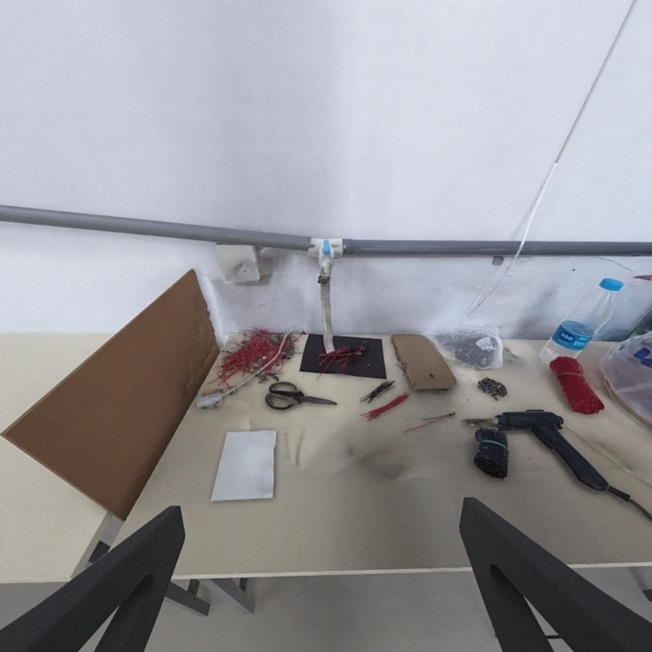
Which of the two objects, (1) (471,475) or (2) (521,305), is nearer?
(1) (471,475)

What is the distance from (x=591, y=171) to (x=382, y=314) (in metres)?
0.49

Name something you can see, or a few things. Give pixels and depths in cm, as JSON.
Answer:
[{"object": "beige flexible duct hose", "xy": [326, 340], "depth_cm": 51.3}, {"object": "black handled scissors", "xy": [302, 399], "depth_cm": 53.3}, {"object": "black sheet", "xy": [367, 368], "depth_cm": 61.4}, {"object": "black soldering gun", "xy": [507, 421], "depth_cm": 48.5}]

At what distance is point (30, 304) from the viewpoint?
0.66m

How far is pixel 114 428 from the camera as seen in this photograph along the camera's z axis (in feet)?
1.24

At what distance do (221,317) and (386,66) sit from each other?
615mm

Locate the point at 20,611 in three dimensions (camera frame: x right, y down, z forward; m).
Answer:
(-0.944, 0.881, 0.779)

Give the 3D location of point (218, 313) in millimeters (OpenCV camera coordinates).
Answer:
(-291, -33, 680)

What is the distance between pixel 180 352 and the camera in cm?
53.3

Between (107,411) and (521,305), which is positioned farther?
(521,305)

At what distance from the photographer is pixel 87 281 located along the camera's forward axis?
62.0 cm

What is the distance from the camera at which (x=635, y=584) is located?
0.85 metres

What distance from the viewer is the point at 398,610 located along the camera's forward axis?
796mm

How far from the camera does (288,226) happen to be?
0.55 metres

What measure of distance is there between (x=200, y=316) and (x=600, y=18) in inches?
34.03

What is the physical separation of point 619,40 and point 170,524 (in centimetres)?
77.2

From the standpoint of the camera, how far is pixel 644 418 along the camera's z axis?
50.1 centimetres

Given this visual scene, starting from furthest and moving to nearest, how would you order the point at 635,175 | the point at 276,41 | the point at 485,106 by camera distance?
the point at 635,175, the point at 485,106, the point at 276,41
